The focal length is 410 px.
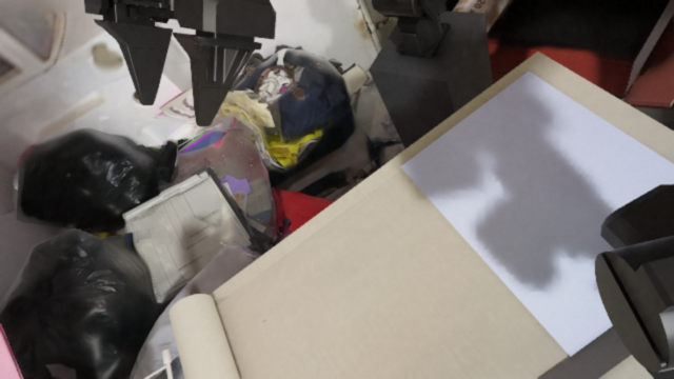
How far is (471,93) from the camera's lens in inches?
27.33

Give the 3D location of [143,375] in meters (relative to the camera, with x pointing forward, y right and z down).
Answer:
(0.704, -0.333, 0.320)

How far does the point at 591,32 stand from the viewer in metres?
0.77

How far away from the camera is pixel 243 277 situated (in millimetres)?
576

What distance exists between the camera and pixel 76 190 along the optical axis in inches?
42.91

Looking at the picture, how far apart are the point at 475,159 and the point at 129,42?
40.3cm

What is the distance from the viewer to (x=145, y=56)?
1.211 ft

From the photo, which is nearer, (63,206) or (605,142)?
(605,142)

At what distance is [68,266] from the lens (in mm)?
774

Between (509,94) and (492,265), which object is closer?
(492,265)

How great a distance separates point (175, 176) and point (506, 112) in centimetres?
99.3

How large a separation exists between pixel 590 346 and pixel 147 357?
2.279 feet

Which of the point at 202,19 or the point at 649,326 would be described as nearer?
the point at 649,326

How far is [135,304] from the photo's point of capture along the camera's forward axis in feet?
2.79

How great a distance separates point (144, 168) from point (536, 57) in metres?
1.03

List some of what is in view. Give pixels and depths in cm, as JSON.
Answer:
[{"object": "black rubbish bag", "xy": [99, 190], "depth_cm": 112.0}, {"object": "cream paper roll", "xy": [192, 316], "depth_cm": 51.0}, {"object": "navy bag", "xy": [293, 100], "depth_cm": 120.8}]

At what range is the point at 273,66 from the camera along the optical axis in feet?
4.35

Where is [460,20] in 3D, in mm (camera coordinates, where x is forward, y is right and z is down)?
(650, 197, -269)
